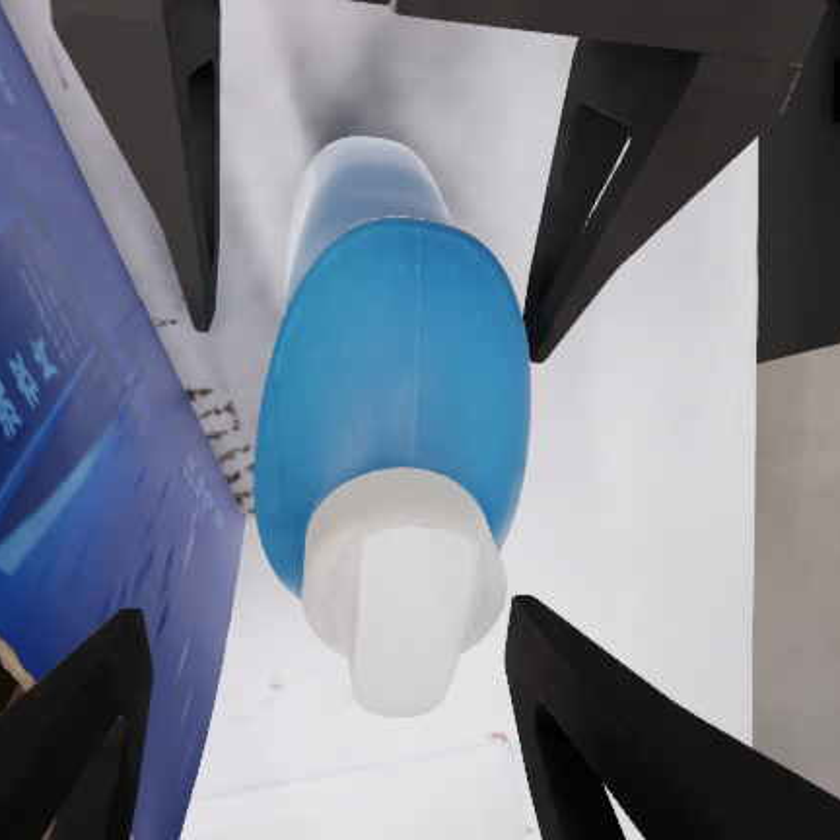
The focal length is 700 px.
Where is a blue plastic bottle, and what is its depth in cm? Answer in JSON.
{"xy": [448, 360], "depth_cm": 11.6}
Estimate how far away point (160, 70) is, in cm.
12.1
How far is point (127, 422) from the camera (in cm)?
23.2
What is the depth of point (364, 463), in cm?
11.4
